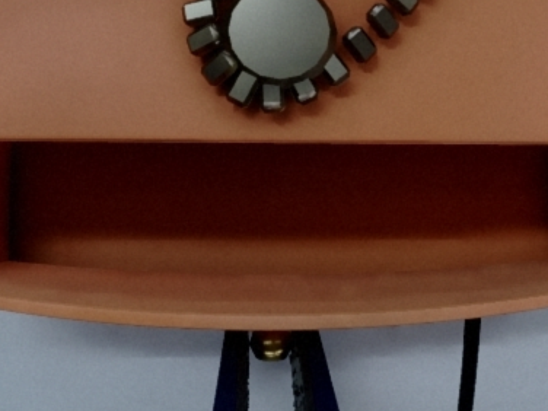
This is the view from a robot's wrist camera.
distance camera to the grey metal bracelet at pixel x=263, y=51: 9.4cm.
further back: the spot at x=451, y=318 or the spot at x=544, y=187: The spot at x=544, y=187.
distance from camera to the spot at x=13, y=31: 9.9cm.
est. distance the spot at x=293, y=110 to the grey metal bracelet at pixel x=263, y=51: 1.5cm.
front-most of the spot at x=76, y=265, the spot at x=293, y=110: The spot at x=293, y=110.
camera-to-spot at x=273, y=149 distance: 17.0cm.
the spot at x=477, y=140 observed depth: 10.4cm.
